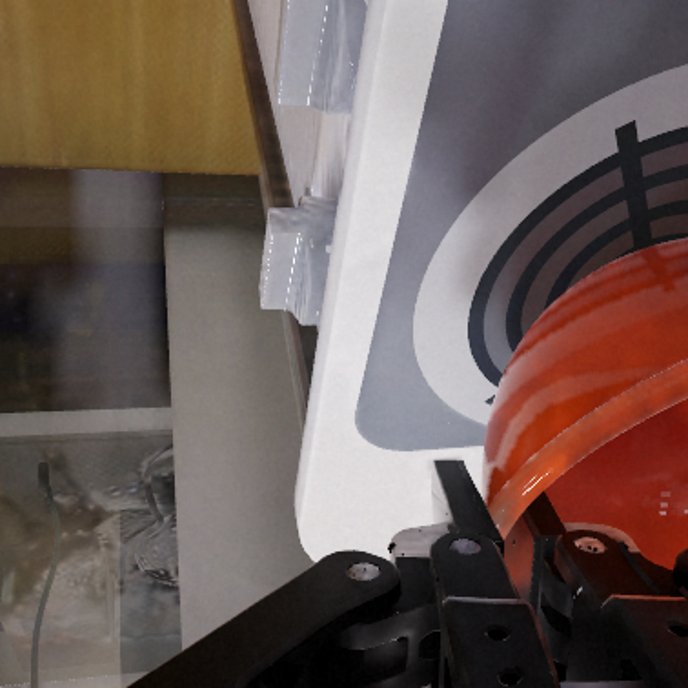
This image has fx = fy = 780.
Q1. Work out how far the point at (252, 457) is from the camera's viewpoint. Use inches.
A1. 26.2 inches.

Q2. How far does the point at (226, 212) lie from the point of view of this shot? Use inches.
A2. 35.0 inches.

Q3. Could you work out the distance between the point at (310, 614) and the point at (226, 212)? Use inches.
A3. 32.0 inches.

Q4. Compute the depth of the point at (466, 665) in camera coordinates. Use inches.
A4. 3.5 inches.

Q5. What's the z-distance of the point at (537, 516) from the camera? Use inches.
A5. 5.6 inches.

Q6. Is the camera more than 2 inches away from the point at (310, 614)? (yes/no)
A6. Yes.

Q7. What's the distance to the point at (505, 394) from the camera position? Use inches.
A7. 6.5 inches.

